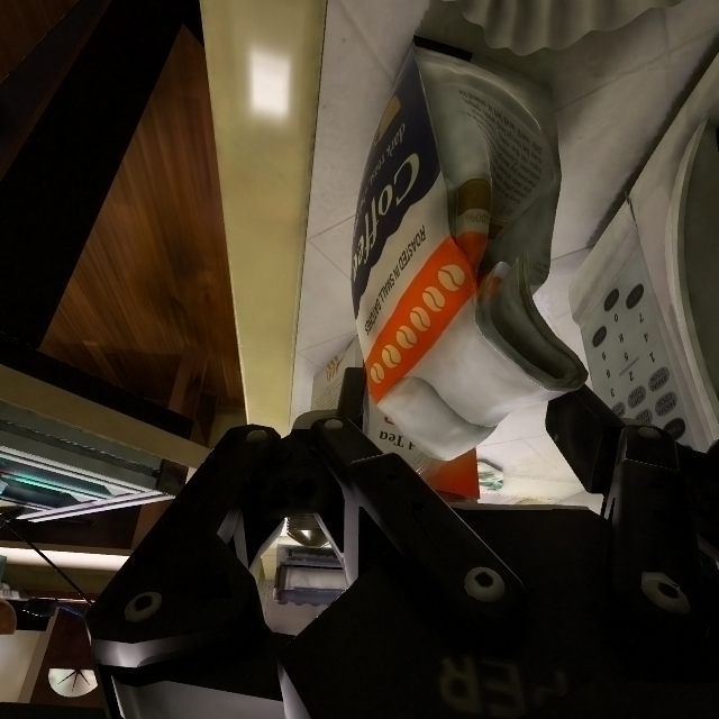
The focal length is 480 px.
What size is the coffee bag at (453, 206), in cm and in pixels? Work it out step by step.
Physical span ≈ 17.8 cm
Opposite edges: (433, 40), (483, 440)
Apparent span = √((483 − 433)² + (440 − 40)²) = 403 px
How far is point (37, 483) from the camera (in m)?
0.542
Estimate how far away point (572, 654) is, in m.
0.065
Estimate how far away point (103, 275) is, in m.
1.827
